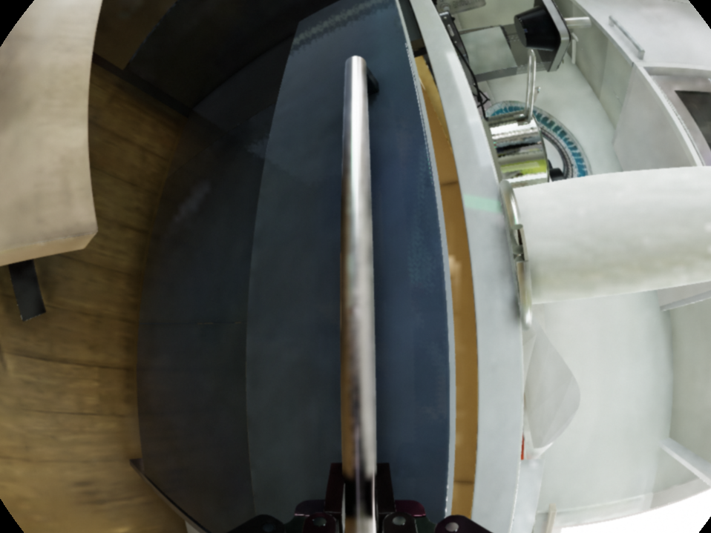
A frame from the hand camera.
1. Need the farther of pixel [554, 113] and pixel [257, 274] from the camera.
Pixel [554, 113] is the more distant one.
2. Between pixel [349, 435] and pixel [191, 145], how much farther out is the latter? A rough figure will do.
55 cm farther.
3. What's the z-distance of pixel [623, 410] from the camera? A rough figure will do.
Roughly 51 cm.
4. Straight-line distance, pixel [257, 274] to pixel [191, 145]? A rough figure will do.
Somewhere around 66 cm.
